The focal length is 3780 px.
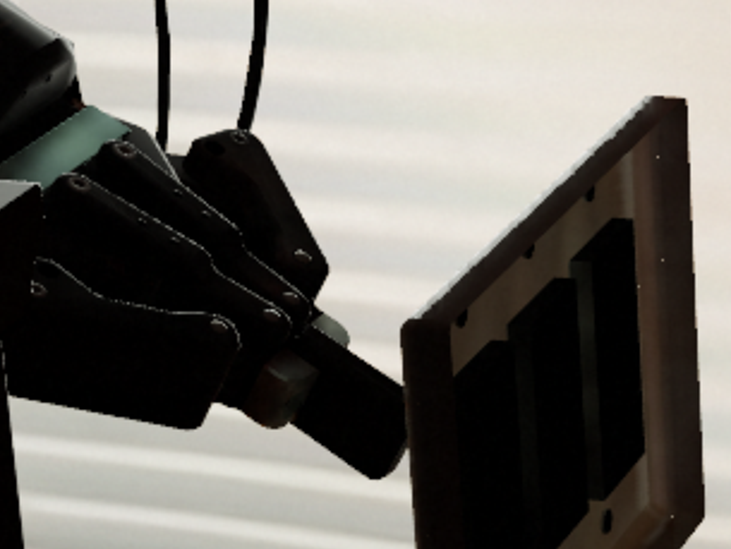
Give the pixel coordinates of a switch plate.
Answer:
(540,411)

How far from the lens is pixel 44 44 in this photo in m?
0.944

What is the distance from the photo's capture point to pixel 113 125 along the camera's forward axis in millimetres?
975

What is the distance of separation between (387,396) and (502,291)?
0.129 ft

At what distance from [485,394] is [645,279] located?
13.4cm

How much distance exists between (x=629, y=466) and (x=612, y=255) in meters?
0.062

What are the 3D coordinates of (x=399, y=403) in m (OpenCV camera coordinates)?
(0.008, 0.032, 0.931)

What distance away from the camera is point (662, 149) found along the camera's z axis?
3.355 ft

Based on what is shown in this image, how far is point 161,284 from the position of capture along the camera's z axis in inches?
36.72

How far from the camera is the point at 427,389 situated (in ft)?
2.871

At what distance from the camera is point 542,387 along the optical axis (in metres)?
0.951

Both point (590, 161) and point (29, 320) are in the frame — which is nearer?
point (29, 320)

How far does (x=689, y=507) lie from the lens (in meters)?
1.058

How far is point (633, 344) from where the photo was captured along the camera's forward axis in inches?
39.92

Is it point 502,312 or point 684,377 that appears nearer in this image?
point 502,312

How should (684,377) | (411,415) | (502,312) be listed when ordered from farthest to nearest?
(684,377) > (502,312) > (411,415)

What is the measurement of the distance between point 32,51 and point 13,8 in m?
0.019

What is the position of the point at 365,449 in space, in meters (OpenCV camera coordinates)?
(0.000, 0.043, 0.936)
